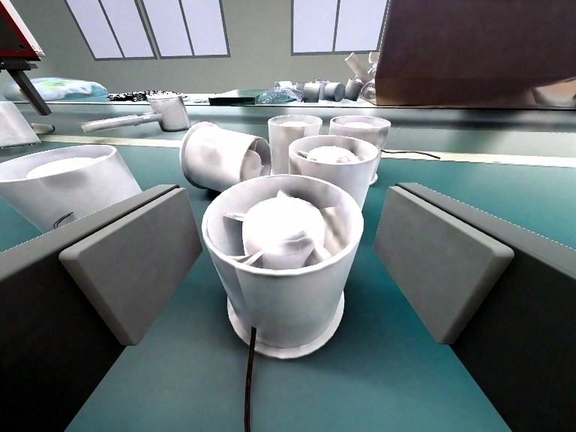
### What is the true 3D distance from the white fan insert at (301,263) to the spot at pixel (86,127)?
Straight line: 0.398 m.

### The spot at pixel (378,313) nearer to the lens than the white fan insert at (301,263)?
no

### Has the spot at pixel (430,331) got more than 0.1 m of space between it and the camera?
no

### Measure the straight-line distance from the spot at pixel (430,331) to the spot at pixel (444,369).
0.044 m or so.

